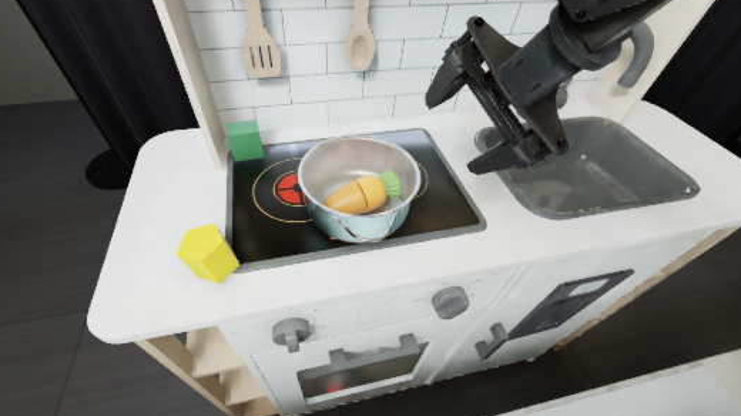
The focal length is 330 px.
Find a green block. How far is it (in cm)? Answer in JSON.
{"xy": [251, 146], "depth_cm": 39.9}
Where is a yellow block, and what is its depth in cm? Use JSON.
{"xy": [213, 255], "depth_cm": 27.5}
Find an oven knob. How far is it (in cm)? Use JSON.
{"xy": [458, 304], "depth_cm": 35.5}
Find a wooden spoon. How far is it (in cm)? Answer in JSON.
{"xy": [358, 52], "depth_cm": 39.0}
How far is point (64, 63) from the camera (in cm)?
91.7
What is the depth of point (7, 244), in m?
0.983
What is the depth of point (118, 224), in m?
0.343
